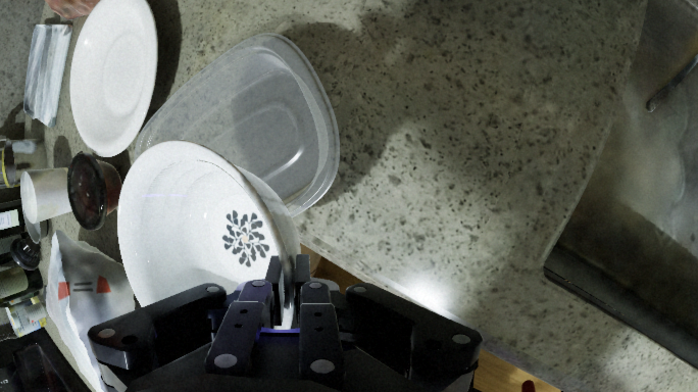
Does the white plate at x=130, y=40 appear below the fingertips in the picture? no
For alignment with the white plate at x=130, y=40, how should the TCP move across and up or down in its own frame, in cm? 22.2 centimetres left, 20.6 centimetres up
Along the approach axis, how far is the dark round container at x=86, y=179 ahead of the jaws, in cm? about 22.5 centimetres
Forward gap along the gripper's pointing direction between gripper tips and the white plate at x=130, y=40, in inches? about 9.3 inches
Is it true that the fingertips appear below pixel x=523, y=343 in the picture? no
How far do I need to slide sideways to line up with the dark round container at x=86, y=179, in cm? 28.9 centimetres left
